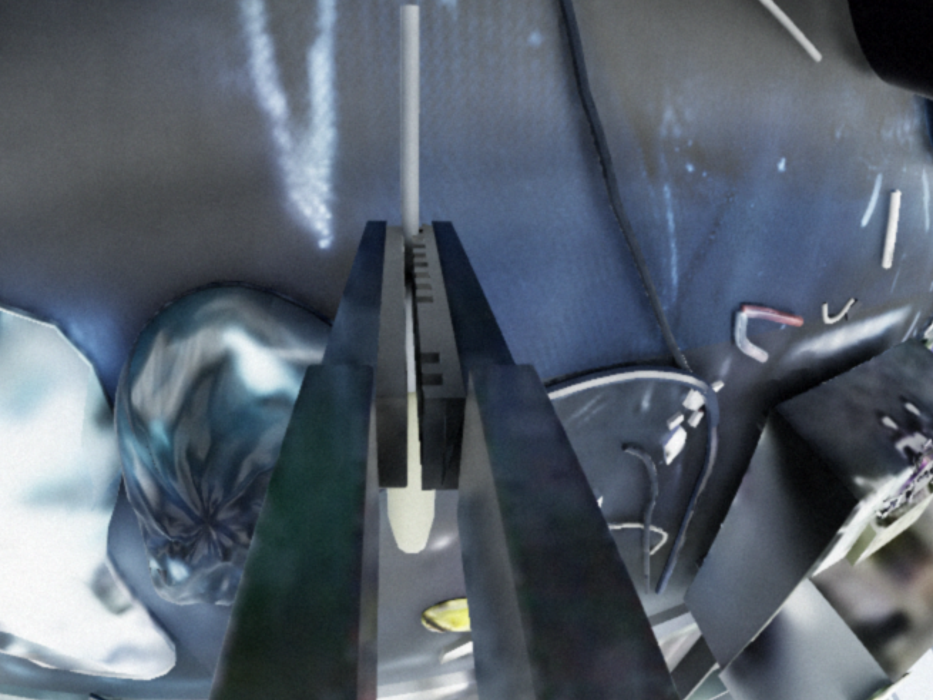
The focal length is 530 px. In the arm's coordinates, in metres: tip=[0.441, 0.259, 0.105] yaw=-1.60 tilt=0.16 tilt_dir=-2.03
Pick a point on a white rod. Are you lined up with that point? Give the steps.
White rod: at (814, 56)
Going straight down, the gripper lands at: (376, 174)
Gap right in the picture ≈ 0.158 m
Gap up in the picture ≈ 0.056 m
Picture right, in the arm's axes = (cos(yaw), sin(yaw)) = (cos(-1.60), sin(-1.60)) = (-0.029, -1.000)
Picture up, in the arm's axes = (-sin(yaw), cos(yaw)) = (1.000, -0.029)
Move = gap right · picture right + gap up · picture up = 0.158 · (-0.029, -1.000) + 0.056 · (1.000, -0.029) = (0.051, -0.160) m
Goal = tip + move = (0.441, 0.259) + (0.051, -0.160) = (0.492, 0.099) m
Distance to move = √(0.051² + (-0.160)²) = 0.168 m
Lined up (within 0.02 m)? 0.168 ≥ 0.02, so no
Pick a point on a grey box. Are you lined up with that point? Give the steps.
Grey box: at (786, 519)
Going straight down, the gripper lands at: (376, 174)
Gap right in the picture ≈ 0.192 m
Gap up in the picture ≈ -0.147 m
Picture right, in the arm's axes = (cos(yaw), sin(yaw)) = (cos(-1.60), sin(-1.60)) = (-0.029, -1.000)
Picture up, in the arm's axes = (-sin(yaw), cos(yaw)) = (1.000, -0.029)
Move = gap right · picture right + gap up · picture up = 0.192 · (-0.029, -1.000) + (-0.147) · (1.000, -0.029) = (-0.153, -0.188) m
Goal = tip + move = (0.441, 0.259) + (-0.153, -0.188) = (0.288, 0.071) m
Distance to move = √((-0.153)² + (-0.188)²) = 0.242 m
Lined up (within 0.02 m)? 0.242 ≥ 0.02, so no
